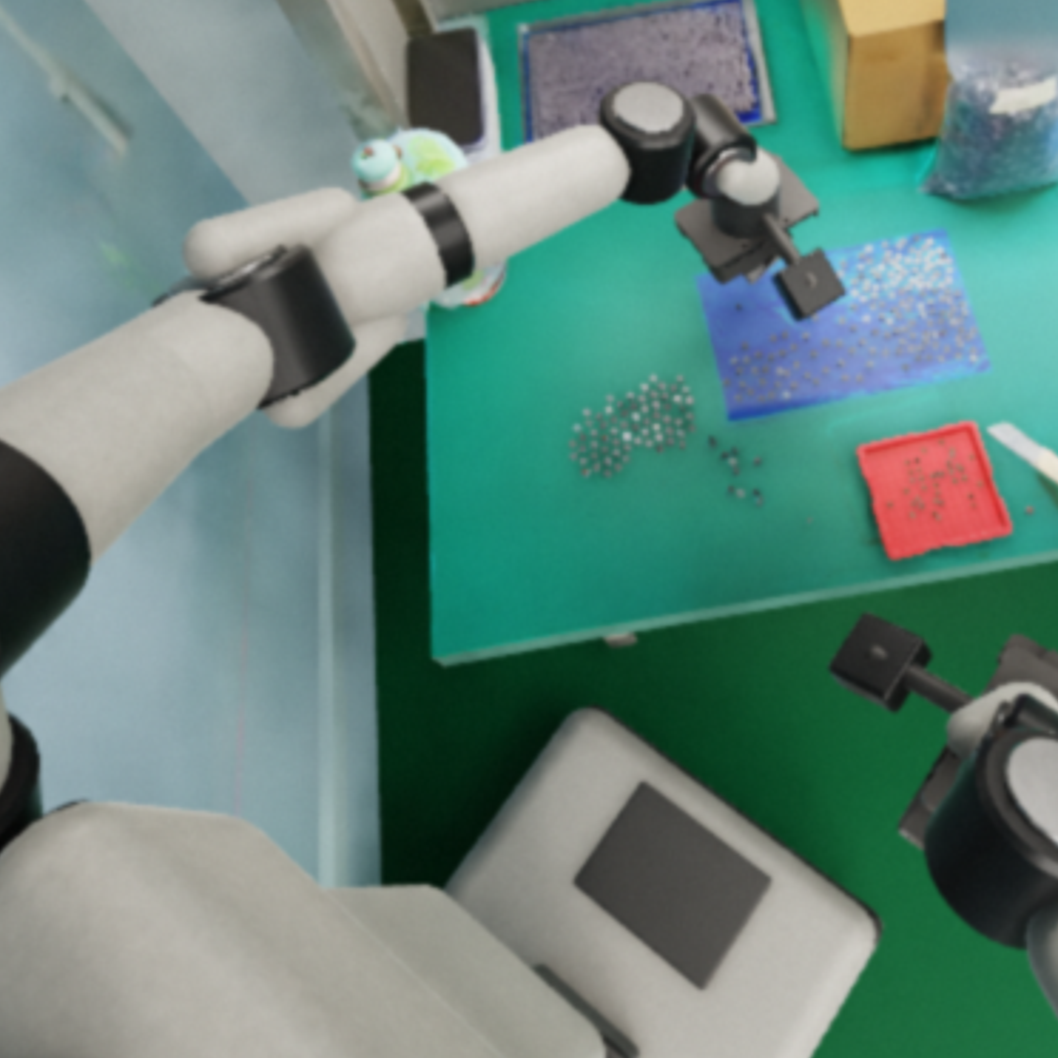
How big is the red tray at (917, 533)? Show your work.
Actual span ≈ 10.0 cm
Edges: (873, 505), (991, 475)
Span in the image = sqrt((991 - 873)^2 + (505 - 475)^2) = 122 px
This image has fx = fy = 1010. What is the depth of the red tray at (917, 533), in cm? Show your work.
Distance from the camera = focal length * actual span / span in the image = 1010 * 10.0 / 122 = 82.8 cm
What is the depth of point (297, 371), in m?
0.514
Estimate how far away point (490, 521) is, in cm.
86.4
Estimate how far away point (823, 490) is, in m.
0.836
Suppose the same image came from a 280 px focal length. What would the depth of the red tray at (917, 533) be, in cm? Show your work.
Distance from the camera = focal length * actual span / span in the image = 280 * 10.0 / 122 = 23.0 cm
